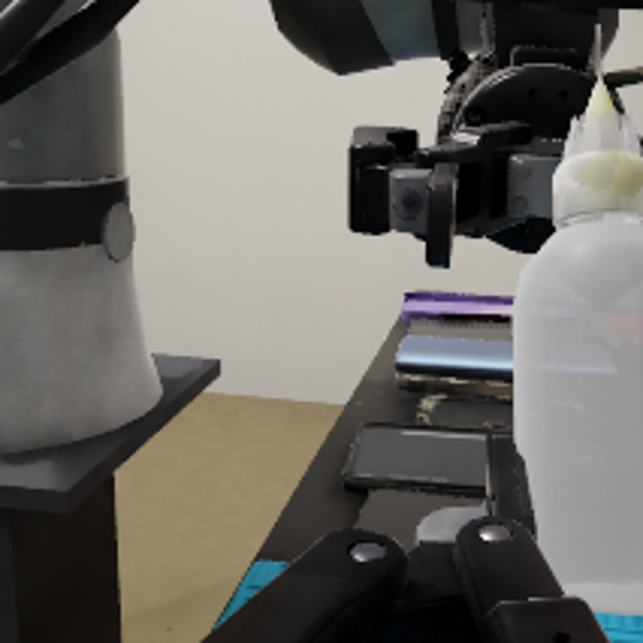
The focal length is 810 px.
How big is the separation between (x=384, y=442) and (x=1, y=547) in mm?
221

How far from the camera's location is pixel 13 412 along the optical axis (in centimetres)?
46.0

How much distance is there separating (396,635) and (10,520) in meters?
0.42

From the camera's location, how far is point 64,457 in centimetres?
45.8

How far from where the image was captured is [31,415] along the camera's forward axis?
0.46 meters

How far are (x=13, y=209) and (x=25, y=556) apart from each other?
8.01 inches

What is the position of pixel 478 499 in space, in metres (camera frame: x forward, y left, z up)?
(0.428, -0.086, -0.095)

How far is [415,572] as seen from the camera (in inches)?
4.70

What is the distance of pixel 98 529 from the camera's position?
23.21 inches

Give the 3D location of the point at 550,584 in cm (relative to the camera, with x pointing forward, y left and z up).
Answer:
(10.4, -3.1, -3.4)

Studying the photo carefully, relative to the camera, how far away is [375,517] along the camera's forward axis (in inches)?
16.24

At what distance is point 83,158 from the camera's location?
0.46 metres

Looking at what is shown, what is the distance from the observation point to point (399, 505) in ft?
1.39
